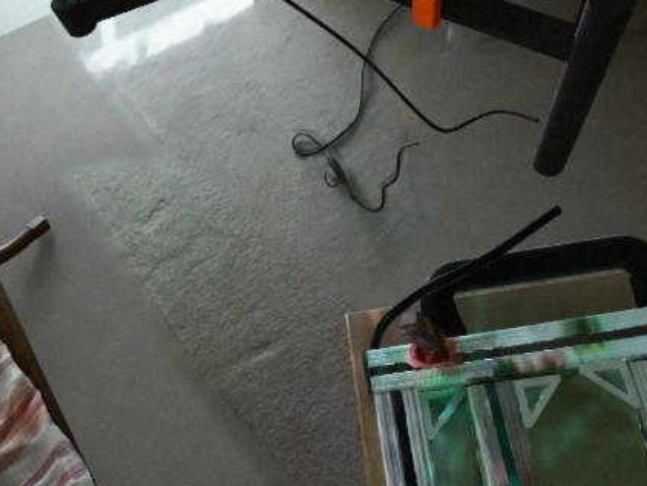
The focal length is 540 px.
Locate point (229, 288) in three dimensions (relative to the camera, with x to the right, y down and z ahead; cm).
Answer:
(-25.9, 12.6, 149.8)

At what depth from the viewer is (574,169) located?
1496 mm

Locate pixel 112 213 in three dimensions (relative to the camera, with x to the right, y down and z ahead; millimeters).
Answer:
(-649, -91, 1674)

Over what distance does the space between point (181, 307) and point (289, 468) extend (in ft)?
1.702

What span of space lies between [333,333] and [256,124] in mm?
747

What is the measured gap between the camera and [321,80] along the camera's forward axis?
1786 millimetres

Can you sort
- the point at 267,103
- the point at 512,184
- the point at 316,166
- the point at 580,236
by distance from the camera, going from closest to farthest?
the point at 580,236 < the point at 512,184 < the point at 316,166 < the point at 267,103

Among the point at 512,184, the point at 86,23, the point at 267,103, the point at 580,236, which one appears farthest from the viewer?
the point at 267,103

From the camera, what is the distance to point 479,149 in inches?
61.90

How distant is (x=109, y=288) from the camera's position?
1.558m

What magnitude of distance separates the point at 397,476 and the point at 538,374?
0.483 ft

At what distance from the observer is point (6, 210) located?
174.5 centimetres

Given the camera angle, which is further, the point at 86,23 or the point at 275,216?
the point at 275,216

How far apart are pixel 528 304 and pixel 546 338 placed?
58 millimetres

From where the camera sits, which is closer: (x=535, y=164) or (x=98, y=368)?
(x=535, y=164)

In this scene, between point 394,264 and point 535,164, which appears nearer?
point 535,164

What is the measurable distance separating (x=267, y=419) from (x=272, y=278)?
372mm

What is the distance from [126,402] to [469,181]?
3.609 ft

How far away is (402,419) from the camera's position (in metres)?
0.447

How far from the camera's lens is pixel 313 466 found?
4.140ft

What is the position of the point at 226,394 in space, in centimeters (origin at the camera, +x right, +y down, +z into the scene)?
(-24.4, 38.1, 136.9)

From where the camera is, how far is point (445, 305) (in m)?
0.478

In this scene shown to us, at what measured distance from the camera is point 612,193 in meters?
1.445
